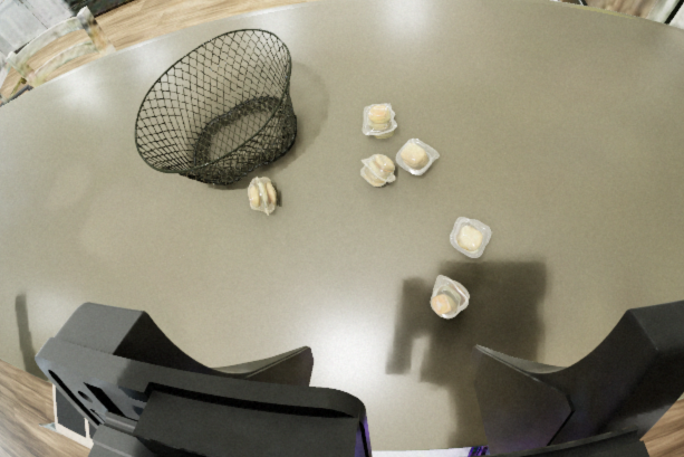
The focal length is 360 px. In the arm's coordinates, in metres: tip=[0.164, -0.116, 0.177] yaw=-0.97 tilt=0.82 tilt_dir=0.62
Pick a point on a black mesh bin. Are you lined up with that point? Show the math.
Black mesh bin: pixel (286, 142)
Spot straight below the gripper: (398, 338)
Gap right in the picture: about -0.131 m
Gap up in the picture: about 0.222 m
Picture right, in the arm's axes = (cos(yaw), sin(yaw)) = (cos(-0.97), sin(-0.97)) = (0.565, -0.825)
Picture up, in the arm's axes = (-sin(yaw), cos(yaw)) = (0.825, 0.565)
Move = gap right * picture right + gap up * picture up = -0.131 * (0.565, -0.825) + 0.222 * (0.825, 0.565) = (0.109, 0.234) m
New position = tip + move = (0.164, -0.116) + (0.109, 0.234) = (0.273, 0.118) m
Distance to move = sqrt(0.109^2 + 0.234^2) = 0.258 m
Lined up (within 0.02 m)? 0.258 >= 0.02, so no
